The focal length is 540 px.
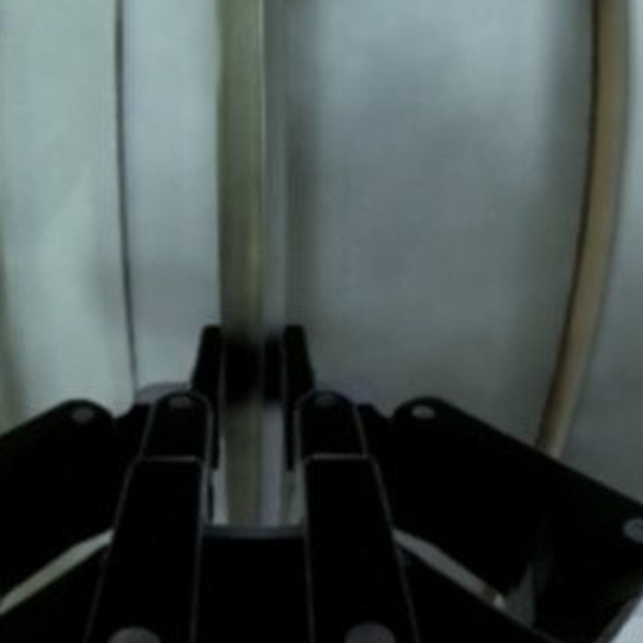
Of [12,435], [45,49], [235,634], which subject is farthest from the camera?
[45,49]

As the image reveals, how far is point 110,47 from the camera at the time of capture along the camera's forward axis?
0.156 metres

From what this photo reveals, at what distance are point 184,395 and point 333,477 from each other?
0.040 metres

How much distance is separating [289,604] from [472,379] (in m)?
0.094

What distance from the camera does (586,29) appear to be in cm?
10.2

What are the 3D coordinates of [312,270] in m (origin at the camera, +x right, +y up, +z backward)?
(-0.003, 0.015, -0.156)

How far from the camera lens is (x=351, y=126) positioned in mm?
136

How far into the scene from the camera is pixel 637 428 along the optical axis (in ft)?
0.338

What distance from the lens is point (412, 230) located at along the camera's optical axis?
0.139m

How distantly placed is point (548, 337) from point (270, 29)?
101 mm

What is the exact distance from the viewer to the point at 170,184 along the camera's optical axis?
0.169m

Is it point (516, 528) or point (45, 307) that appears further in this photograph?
point (45, 307)

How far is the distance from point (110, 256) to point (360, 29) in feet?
0.396

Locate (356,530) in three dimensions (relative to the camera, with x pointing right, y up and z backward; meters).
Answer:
(0.005, -0.029, -0.072)

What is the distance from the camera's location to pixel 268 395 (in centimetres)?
14.2

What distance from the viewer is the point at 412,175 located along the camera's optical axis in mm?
134

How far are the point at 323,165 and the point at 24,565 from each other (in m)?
0.120

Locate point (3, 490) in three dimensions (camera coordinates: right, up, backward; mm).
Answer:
(-51, -31, -78)

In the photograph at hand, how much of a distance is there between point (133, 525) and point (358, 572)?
0.030 meters

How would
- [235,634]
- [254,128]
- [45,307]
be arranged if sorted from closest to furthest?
[235,634] < [254,128] < [45,307]

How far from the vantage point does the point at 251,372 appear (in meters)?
0.138

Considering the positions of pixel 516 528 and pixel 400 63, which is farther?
pixel 400 63

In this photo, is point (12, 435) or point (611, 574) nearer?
point (611, 574)
